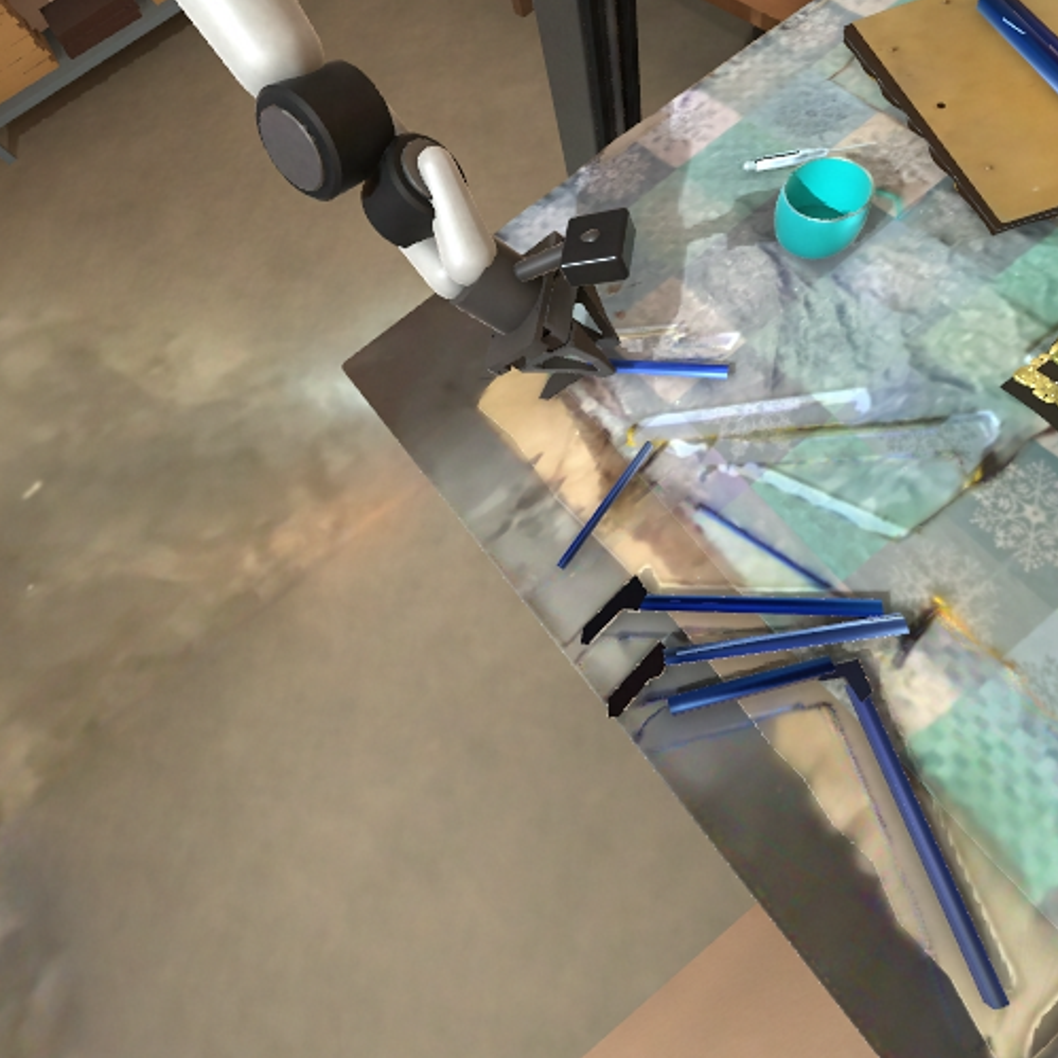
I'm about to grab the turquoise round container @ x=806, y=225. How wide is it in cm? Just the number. 7.3
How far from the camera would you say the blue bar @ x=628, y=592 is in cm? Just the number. 42.5
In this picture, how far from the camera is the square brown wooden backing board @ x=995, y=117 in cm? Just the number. 50.3
